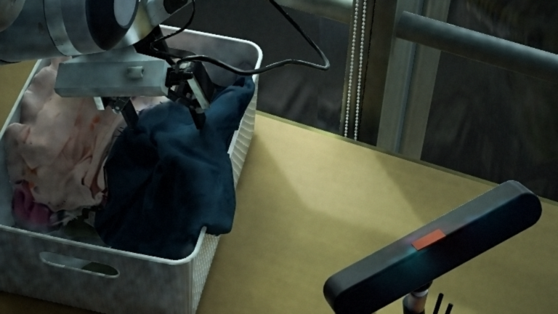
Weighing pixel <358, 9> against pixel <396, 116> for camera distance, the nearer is pixel <358, 9>.
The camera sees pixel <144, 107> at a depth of 1.5 m.
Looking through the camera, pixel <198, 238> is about 1.4 m away.
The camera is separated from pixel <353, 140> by 1.7 m.
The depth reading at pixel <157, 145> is 1.5 m.
